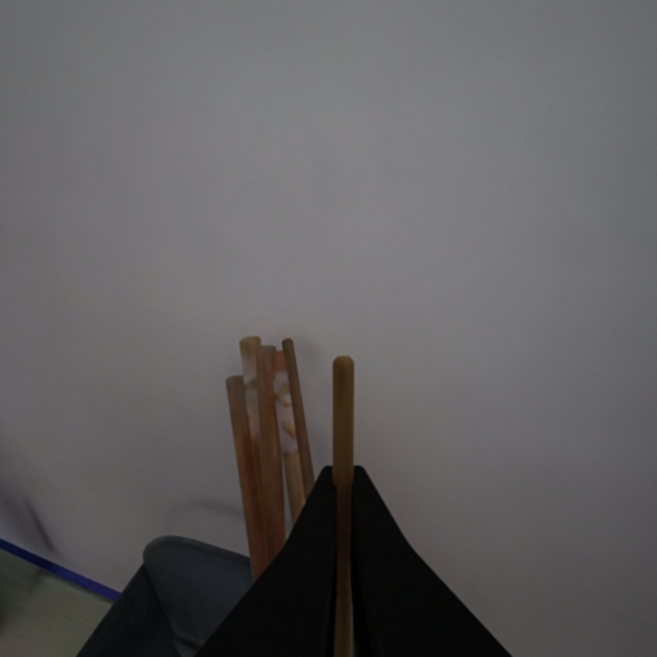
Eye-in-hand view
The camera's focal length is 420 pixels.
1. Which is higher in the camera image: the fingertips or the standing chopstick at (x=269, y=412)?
The standing chopstick at (x=269, y=412) is higher in the camera image.
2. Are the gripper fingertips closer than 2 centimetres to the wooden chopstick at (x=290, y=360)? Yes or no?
No.
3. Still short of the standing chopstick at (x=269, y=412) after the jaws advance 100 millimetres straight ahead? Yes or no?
No.
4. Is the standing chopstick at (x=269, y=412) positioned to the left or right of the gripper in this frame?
Left, that's it.
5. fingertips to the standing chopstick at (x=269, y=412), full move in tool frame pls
Shift 2.6 centimetres to the left, 1.4 centimetres down and 4.9 centimetres forward.
